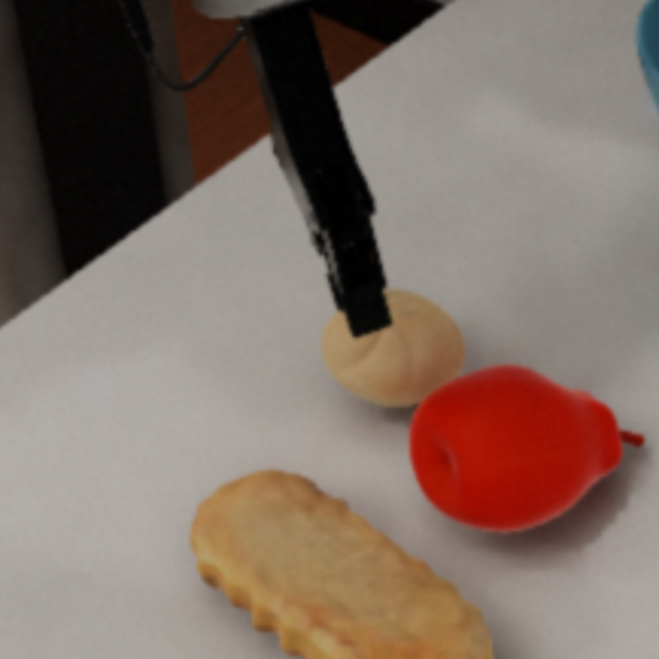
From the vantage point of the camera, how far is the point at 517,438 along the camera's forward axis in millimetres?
898

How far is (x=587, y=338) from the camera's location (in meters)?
1.03

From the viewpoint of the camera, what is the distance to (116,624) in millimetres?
914

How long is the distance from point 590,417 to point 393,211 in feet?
0.72

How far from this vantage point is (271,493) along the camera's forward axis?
919 millimetres

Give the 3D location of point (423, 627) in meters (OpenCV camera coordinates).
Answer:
(0.038, 0.119, 0.858)

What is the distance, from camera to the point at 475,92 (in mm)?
1181

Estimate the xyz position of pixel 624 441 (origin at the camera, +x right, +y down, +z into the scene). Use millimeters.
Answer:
(131, 50, 959)

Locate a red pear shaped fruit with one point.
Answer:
(496,460)

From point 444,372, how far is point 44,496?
0.624 feet

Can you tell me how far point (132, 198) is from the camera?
1481 millimetres

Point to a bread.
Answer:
(320, 557)

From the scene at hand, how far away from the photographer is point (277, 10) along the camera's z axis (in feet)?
2.71

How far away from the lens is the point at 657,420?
3.229 feet
